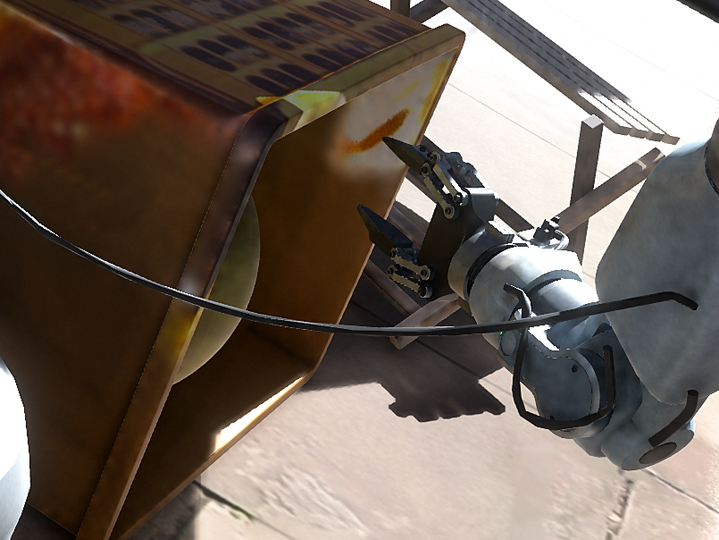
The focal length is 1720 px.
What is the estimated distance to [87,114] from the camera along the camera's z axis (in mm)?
1207

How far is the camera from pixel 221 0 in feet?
4.608

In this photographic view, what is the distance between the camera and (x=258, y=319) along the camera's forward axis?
0.931 metres

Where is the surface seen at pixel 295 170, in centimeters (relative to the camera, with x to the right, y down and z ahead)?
(-6.2, -9.6, 165.3)

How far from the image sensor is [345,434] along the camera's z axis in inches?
65.06

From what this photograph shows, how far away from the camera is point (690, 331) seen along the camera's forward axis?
97.3cm

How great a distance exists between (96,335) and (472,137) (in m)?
1.483

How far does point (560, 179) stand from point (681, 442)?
1606mm

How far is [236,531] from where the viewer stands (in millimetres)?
1428

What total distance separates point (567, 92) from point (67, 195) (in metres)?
0.850

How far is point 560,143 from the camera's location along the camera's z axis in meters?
2.871

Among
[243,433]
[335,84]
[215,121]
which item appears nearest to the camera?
[215,121]

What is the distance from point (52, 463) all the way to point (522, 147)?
61.93 inches

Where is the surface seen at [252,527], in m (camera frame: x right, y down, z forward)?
(-0.090, 0.216, 1.445)

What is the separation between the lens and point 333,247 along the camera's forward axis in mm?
1663

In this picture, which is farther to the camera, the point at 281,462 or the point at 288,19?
the point at 281,462
